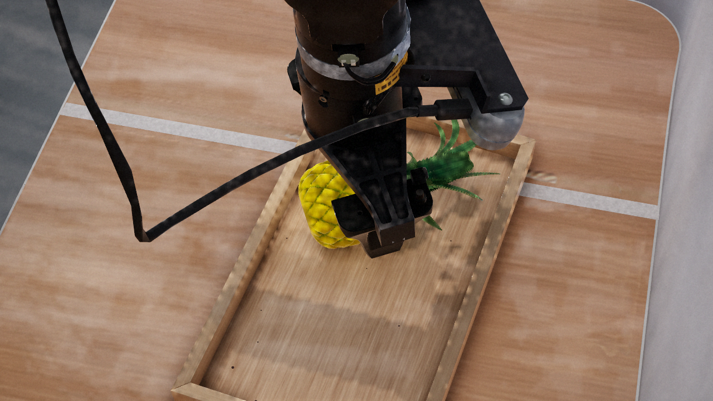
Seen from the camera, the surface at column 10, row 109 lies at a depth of 1713 mm.
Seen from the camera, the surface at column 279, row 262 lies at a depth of 672 mm.
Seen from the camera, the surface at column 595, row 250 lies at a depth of 683 mm.
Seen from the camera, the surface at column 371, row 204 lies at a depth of 552 mm.
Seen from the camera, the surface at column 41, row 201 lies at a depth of 711 mm.
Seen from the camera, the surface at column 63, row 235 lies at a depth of 695 mm.
